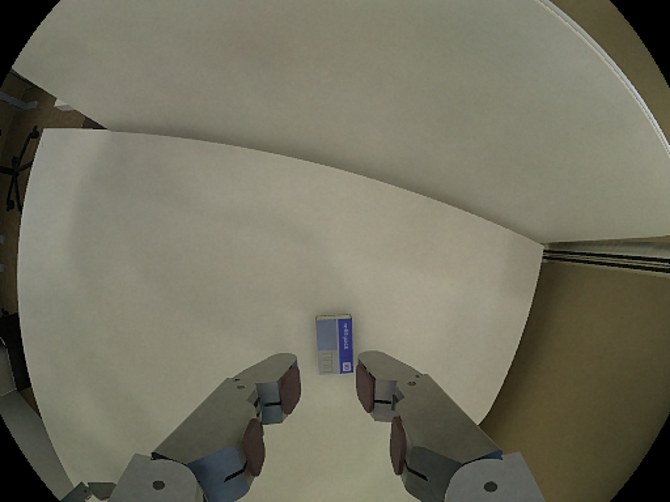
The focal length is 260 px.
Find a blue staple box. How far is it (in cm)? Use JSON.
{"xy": [339, 347], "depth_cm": 21.8}
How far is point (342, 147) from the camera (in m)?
0.178
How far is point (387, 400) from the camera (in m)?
0.139
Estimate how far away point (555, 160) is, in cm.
9.5
